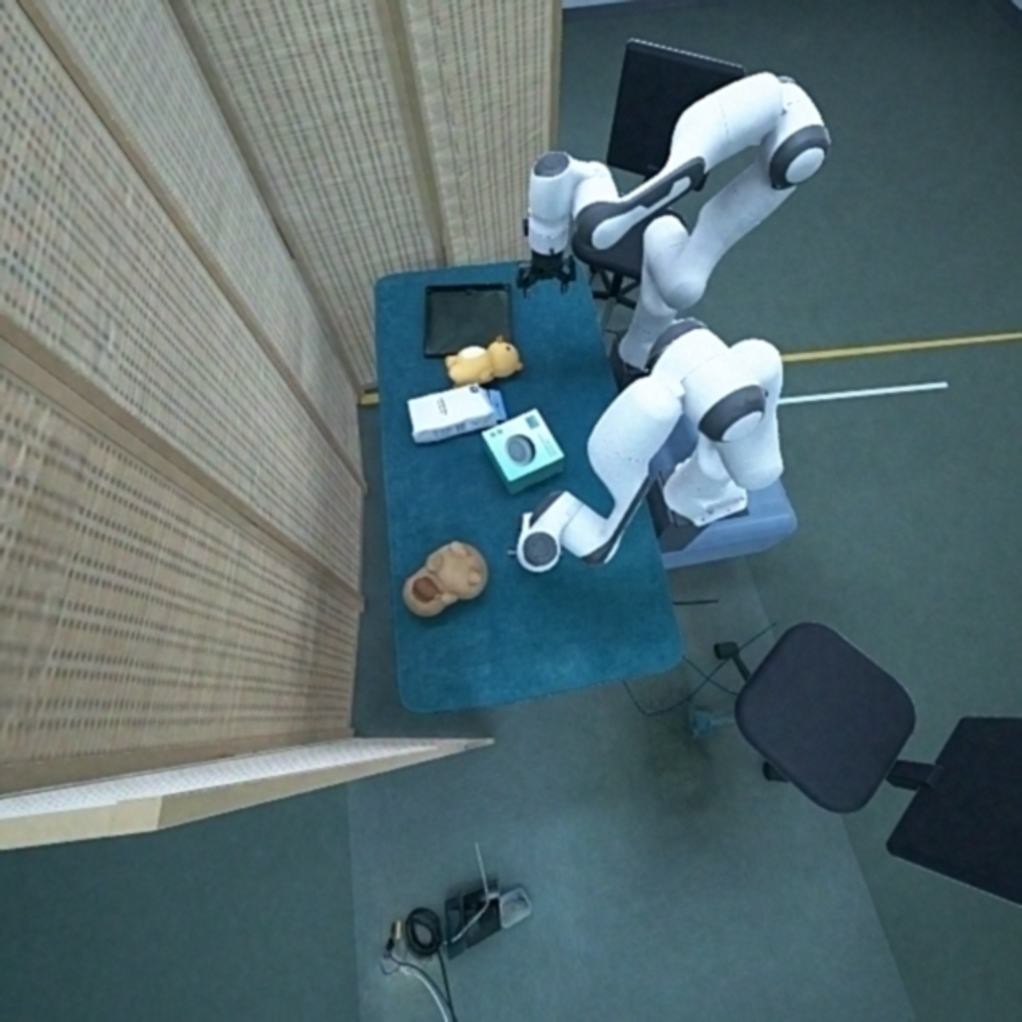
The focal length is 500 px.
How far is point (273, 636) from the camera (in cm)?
126.8
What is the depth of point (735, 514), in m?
1.36
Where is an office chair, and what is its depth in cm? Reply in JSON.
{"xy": [807, 709], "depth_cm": 144.7}
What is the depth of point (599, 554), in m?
1.00
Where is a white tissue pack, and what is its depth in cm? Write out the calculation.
Pixel: (470, 403)
Opposite edges: (412, 423), (501, 400)
Apparent size = sqrt((501 - 412)^2 + (423 - 400)^2) = 92 px
Physical size: about 27.2 cm
Distance = focal length * physical size / apparent size = 500 * 27.2 / 92 = 147.8 cm
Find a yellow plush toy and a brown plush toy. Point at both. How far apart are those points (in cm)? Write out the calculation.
Yellow plush toy: at (475, 361), depth: about 144.6 cm
Brown plush toy: at (451, 566), depth: about 119.6 cm
Gap across the image: about 56.4 cm
Depth gap = 144.6 - 119.6 = 25.0 cm
Straight-line distance = sqrt(gap across the image^2 + depth gap^2) = sqrt(56.4^2 + 25.0^2) = 61.7 cm
